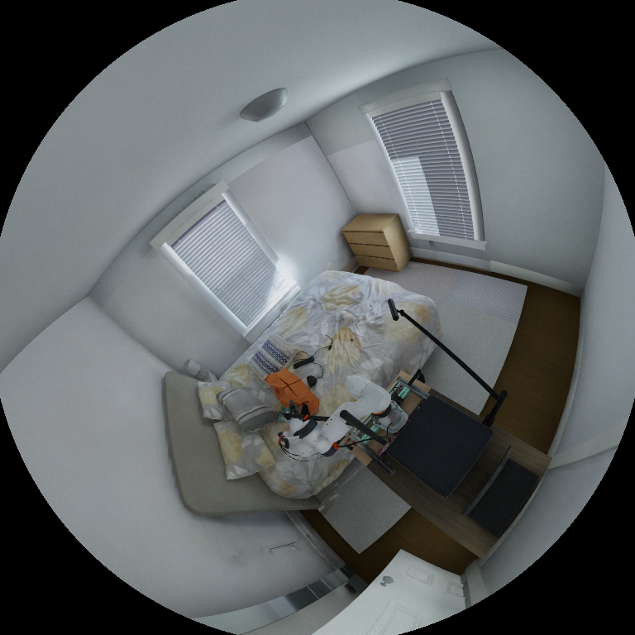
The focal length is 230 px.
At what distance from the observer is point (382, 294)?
79.58 inches

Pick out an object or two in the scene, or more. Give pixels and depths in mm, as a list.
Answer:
- blue patterned pillow (273,349): 2148 mm
- gray striped pillow (238,398): 1795 mm
- floral pillow (234,444): 1454 mm

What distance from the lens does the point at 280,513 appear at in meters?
1.431

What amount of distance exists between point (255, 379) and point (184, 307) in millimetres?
1230

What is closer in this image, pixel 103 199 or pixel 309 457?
pixel 103 199

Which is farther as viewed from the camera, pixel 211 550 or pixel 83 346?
pixel 83 346

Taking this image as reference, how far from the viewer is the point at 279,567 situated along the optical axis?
2.533ft

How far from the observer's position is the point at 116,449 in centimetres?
76.3

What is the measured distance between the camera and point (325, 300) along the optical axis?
2.417m

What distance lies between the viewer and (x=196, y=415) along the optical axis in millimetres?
1683

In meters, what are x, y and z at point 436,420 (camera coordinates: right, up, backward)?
(0.600, -0.521, -0.951)

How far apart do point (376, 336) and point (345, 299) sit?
60.1 centimetres

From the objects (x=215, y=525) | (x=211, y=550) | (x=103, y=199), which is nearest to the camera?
(x=103, y=199)

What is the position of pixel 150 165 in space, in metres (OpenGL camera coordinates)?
(-0.787, 0.716, -0.685)

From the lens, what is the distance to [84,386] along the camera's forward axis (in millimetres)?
854

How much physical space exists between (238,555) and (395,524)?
1.216 m

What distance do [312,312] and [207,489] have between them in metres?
1.923

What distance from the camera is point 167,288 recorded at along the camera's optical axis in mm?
2176
